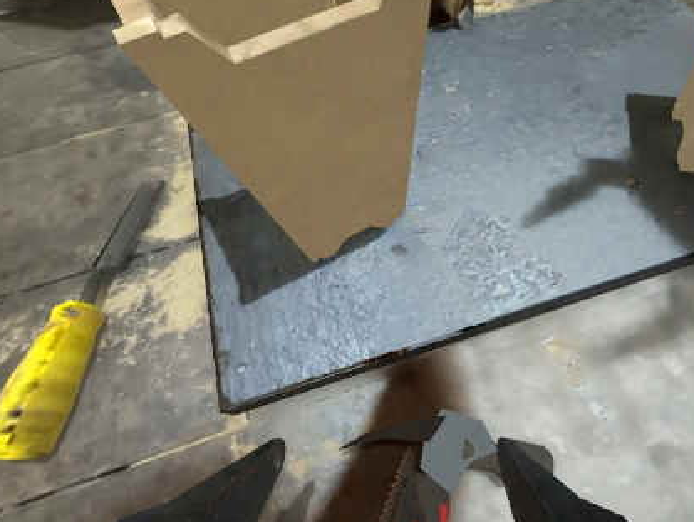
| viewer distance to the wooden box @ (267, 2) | 0.218 metres |
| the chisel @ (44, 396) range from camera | 0.266 metres |
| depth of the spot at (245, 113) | 0.160 metres |
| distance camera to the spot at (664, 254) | 0.206 metres |
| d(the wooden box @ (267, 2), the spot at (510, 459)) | 0.247 metres |
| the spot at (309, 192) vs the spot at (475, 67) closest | The spot at (309, 192) |
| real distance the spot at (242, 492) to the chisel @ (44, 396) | 0.271 metres |
